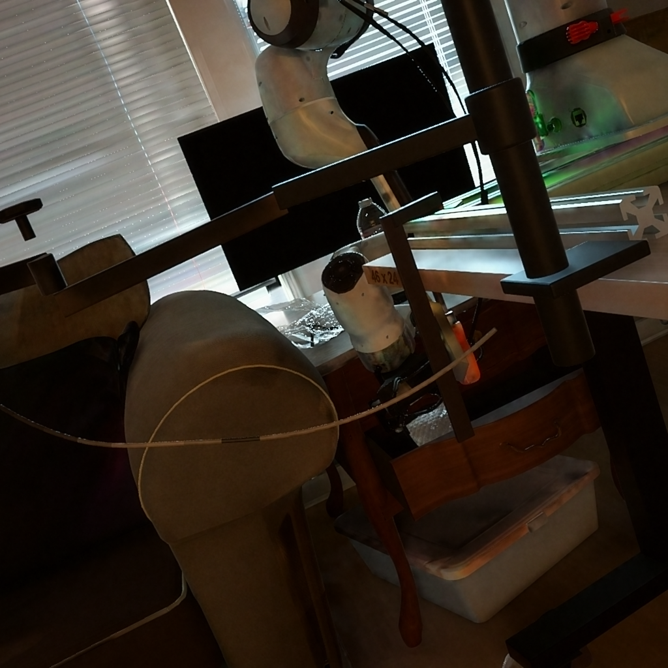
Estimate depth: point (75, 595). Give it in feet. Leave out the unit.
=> 3.7
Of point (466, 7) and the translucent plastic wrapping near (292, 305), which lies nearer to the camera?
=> point (466, 7)
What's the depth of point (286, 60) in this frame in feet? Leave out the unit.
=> 3.6
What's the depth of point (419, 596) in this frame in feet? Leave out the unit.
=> 4.9
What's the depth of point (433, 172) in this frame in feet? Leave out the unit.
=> 5.8
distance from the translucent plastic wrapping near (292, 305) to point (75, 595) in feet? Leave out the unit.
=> 2.5
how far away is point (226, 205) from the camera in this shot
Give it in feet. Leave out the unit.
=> 5.4
